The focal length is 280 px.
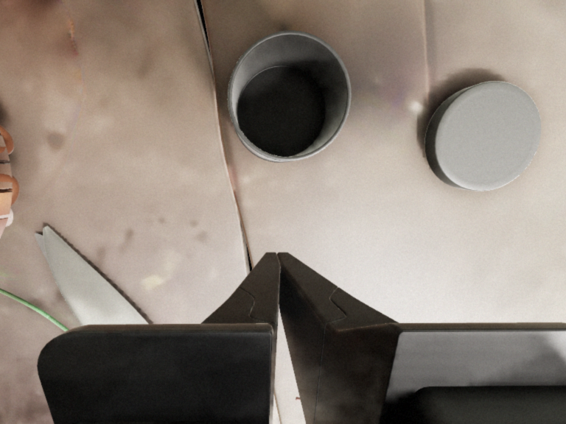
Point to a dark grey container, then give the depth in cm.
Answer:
(295, 91), 17.0 cm

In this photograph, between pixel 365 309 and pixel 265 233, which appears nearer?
pixel 365 309

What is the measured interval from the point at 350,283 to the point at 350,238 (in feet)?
0.109

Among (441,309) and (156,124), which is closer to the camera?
(156,124)

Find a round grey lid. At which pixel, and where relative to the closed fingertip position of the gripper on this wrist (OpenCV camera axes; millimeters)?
(486,129), offset (123, -70, 71)

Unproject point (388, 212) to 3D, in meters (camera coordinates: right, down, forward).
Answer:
(0.068, 0.000, 0.194)

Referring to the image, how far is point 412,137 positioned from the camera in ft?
0.613

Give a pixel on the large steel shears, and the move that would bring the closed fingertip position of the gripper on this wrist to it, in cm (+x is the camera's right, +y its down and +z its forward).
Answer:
[90, 287], offset (-12.8, 3.1, 6.8)

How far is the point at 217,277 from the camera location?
0.193 m

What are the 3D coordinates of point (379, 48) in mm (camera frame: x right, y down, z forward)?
(57, -98, 175)

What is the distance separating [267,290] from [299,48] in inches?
4.86

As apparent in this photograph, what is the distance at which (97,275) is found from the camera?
0.178 metres

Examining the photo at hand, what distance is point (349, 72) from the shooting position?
0.574 feet

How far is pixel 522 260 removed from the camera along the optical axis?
0.692ft

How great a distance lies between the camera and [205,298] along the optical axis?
0.195 m

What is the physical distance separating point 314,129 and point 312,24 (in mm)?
60

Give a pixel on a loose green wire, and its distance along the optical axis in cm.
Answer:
(55, 320), 18.2 cm

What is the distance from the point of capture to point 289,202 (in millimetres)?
186

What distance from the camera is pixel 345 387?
1.96 inches

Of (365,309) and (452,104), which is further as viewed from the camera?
(452,104)

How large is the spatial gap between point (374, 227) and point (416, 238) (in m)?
0.030
